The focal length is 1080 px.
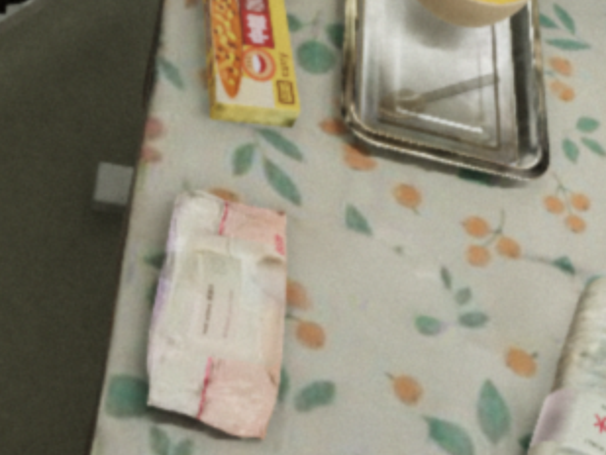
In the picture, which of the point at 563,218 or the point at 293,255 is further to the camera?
the point at 563,218

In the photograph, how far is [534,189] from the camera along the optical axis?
882 mm

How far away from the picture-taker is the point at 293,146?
82.7cm

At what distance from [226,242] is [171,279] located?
58mm

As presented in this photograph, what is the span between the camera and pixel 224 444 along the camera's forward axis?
68.4 centimetres

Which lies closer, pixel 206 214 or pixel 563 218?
pixel 206 214

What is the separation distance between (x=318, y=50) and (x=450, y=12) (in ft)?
0.36

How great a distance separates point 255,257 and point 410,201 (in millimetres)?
153

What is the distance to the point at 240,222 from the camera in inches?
29.78

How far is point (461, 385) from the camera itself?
761 mm

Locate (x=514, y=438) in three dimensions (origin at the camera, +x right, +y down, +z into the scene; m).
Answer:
(0.148, 0.148, 0.751)

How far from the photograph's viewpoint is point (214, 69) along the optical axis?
81.5 cm

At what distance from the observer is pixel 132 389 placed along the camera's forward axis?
685 mm

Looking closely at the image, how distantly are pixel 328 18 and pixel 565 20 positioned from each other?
239mm

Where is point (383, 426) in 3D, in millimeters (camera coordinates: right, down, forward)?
(54, 134, 725)

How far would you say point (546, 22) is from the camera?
0.99 meters
